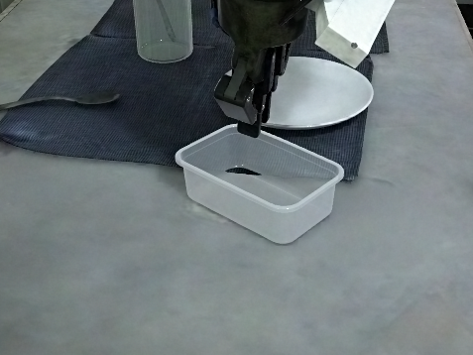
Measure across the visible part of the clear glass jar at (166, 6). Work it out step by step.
True span ≈ 7.8 cm
Opposite edges: (134, 10), (191, 4)
Span in the image = √((191 - 134)² + (10 - 4)²) = 57 px
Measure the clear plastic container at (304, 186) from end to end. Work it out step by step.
True span ≈ 16.4 cm
Opposite edges: (183, 147), (330, 213)
Span in the image = √((330 - 183)² + (213 - 147)²) = 161 px
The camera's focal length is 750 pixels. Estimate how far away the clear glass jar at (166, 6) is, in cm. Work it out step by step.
Depth = focal length · true span / span in the image = 750 · 7.8 / 57 = 102.6 cm
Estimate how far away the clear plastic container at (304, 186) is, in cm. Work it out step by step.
Depth = focal length · true span / span in the image = 750 · 16.4 / 161 = 76.4 cm
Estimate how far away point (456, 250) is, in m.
0.714
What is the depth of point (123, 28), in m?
1.164
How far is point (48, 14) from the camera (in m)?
1.212
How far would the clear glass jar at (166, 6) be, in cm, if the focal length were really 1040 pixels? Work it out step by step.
Depth = focal length · true span / span in the image = 1040 · 7.8 / 57 = 142.3 cm
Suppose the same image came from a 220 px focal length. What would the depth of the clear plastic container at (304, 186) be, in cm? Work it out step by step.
Depth = focal length · true span / span in the image = 220 · 16.4 / 161 = 22.4 cm
